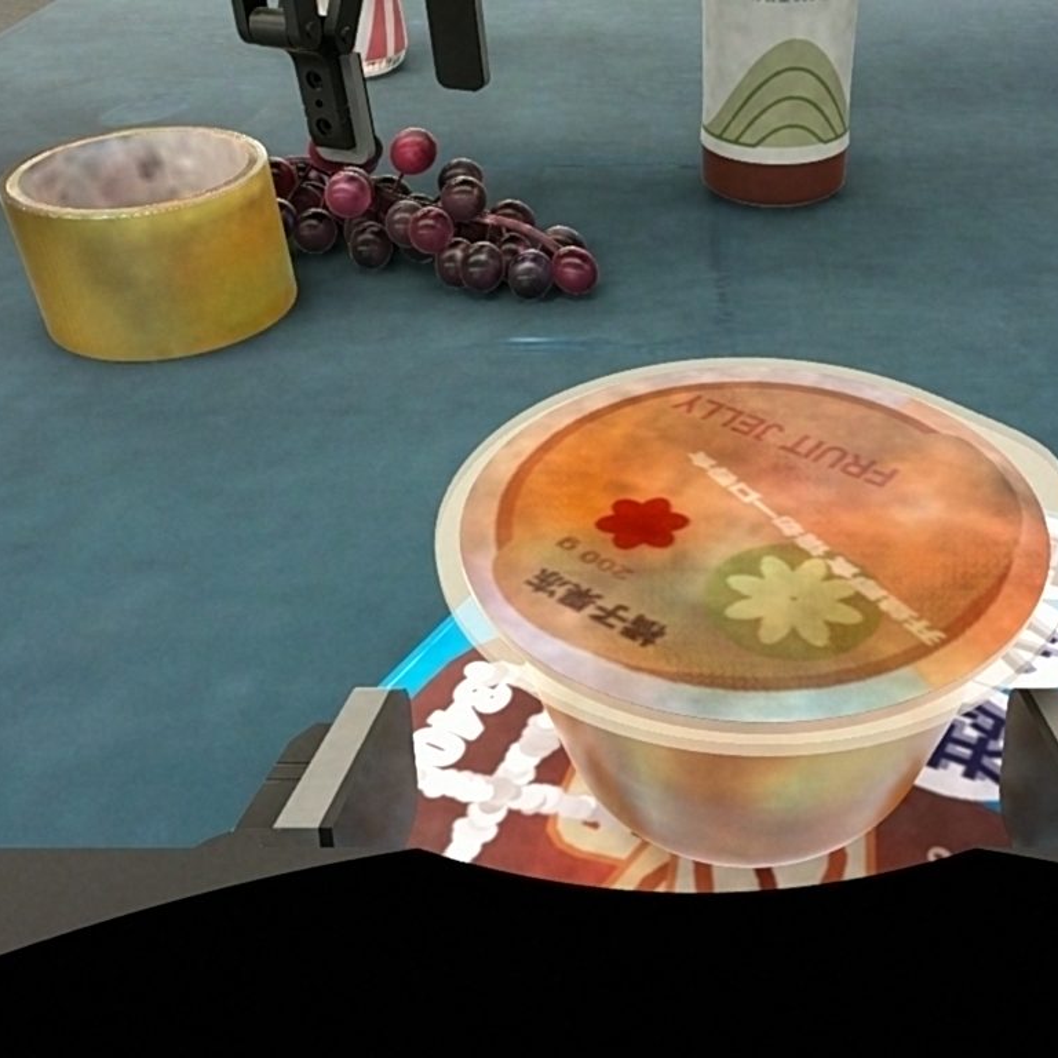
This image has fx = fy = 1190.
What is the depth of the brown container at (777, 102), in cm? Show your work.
Physical size ≈ 6.4 cm
Opposite edges: (702, 102), (848, 103)
Apparent size = √((848 - 702)² + (103 - 102)²) = 146 px
Depth = focal length × physical size / apparent size = 1190 × 6.4 / 146 = 52.2 cm
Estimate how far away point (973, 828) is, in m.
0.196
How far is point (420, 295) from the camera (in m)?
0.465
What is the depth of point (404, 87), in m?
0.678
